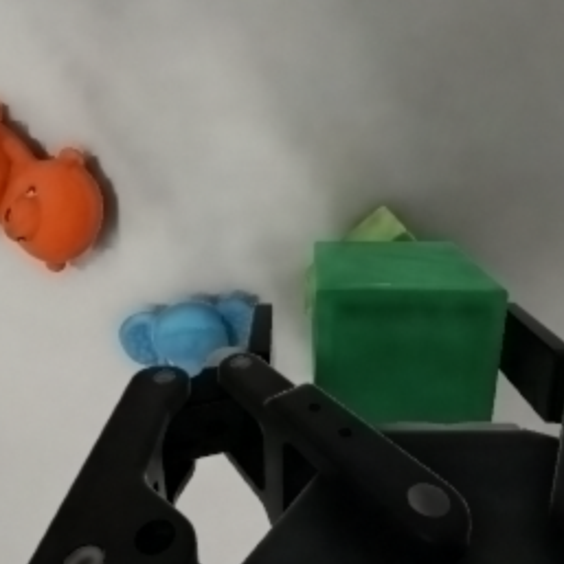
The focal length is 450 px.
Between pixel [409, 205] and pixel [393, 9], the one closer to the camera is pixel [393, 9].
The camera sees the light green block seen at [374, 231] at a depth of 8 inches.
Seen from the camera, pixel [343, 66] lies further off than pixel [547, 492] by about 5 inches.
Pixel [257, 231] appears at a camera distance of 9 inches.
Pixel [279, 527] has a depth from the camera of 3 inches.
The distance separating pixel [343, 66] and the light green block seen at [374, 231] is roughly 3 inches.
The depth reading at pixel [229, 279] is 10 inches.
